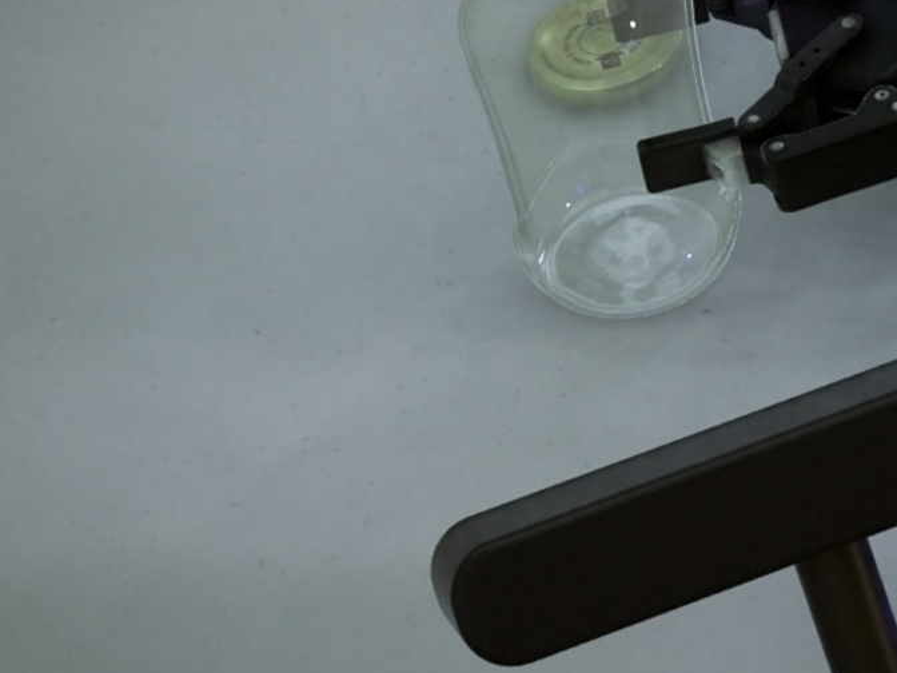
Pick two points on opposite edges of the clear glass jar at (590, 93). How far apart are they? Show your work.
Actual size ~ 8.4 cm
Endpoints: (485, 118), (700, 68)
Size in the image = sqrt((700 - 485)**2 + (118 - 68)**2) = 221 px
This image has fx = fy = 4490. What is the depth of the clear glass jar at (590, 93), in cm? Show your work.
Depth = focal length * actual size / size in the image = 4490 * 8.4 / 221 = 170.7 cm
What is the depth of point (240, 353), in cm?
176.0
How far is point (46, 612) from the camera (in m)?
1.673
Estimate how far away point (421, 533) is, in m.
1.668
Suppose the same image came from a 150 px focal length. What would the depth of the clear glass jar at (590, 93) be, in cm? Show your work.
Depth = focal length * actual size / size in the image = 150 * 8.4 / 221 = 5.7 cm
